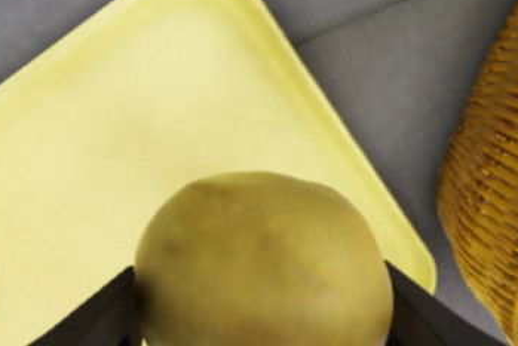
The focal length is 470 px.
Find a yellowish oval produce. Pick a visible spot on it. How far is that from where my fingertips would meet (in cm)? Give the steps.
Where the fingertips would meet: at (257, 283), depth: about 11.3 cm
Yellowish oval produce: at (306, 290), depth: about 7.3 cm
Forward = object depth - fingertip depth = 7.3 - 11.3 = -4.0 cm
Right of the fingertips: about 0.8 cm
Down from the fingertips: about -1.4 cm
Total distance = sqrt(forward^2 + right^2 + down^2) = sqrt((-4.0)^2 + 0.8^2 + (-1.4)^2) = 4.3 cm
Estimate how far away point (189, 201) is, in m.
0.089
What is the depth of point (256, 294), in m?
0.076
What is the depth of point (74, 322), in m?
0.080
